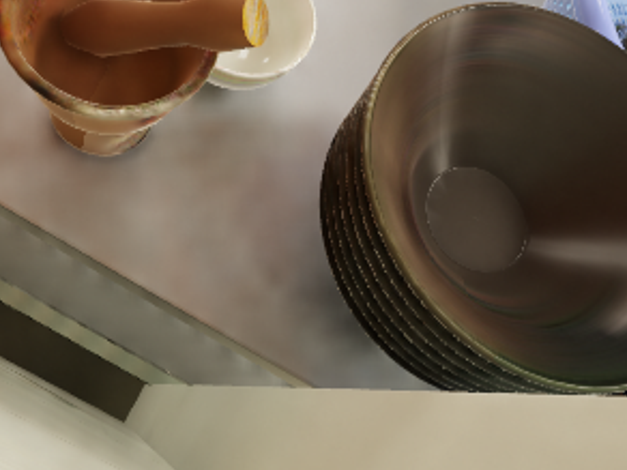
Q1. Need to know if the dark brown bowl at [486, 101] is further from the camera than the pestle at [220, 18].
A1. Yes

Q2. Need to know if the spot at pixel [428, 26] is further from the camera than the spot at pixel [80, 204].
A2. No

Q3. Need to know if the spot at pixel [441, 7] is further from the camera than the spot at pixel [132, 46].
A3. Yes

Q4. Need to know if the spot at pixel [172, 372] is further from the camera than the spot at pixel [490, 13].
A4. Yes

